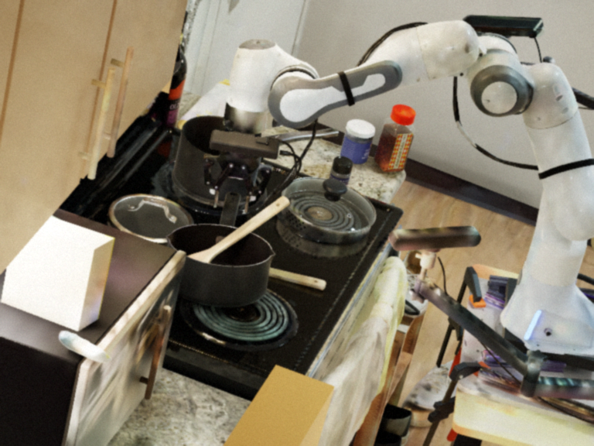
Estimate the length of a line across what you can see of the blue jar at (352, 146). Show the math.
True span ≈ 6.5 cm
Edge pixels: (342, 144), (369, 151)
Apparent span = √((369 − 342)² + (151 − 144)²) = 28 px
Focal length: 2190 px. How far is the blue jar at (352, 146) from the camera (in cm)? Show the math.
Depth = focal length × true span / apparent span = 2190 × 6.5 / 28 = 508.4 cm
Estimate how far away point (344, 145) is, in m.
4.97
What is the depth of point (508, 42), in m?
4.36
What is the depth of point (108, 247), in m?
3.66
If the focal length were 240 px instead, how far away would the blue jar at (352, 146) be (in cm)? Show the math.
Depth = focal length × true span / apparent span = 240 × 6.5 / 28 = 55.7 cm
